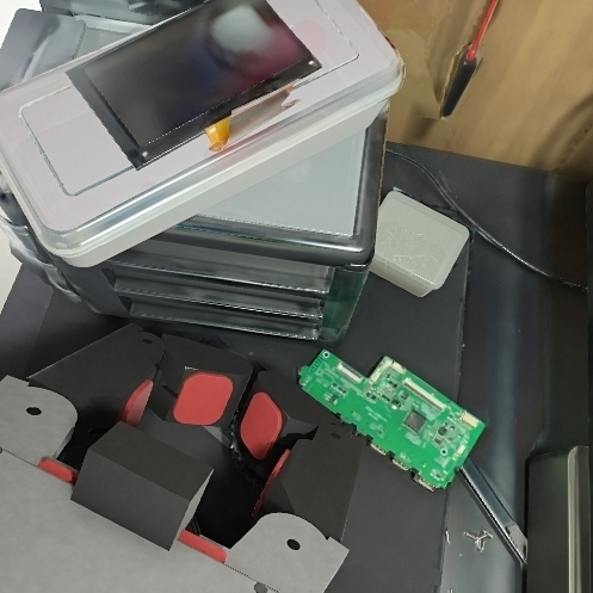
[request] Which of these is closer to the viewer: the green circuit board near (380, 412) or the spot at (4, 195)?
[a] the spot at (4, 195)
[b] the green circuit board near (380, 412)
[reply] a
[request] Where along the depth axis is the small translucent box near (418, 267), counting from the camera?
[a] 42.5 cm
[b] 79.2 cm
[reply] a
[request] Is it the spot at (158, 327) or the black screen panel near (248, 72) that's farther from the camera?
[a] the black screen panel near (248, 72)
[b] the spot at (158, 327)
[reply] b
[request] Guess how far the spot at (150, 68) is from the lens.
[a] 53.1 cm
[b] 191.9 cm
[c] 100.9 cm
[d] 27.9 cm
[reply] d
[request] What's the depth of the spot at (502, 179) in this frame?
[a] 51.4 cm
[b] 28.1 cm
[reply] a
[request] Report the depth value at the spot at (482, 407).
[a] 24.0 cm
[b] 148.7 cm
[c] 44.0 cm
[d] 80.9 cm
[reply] c
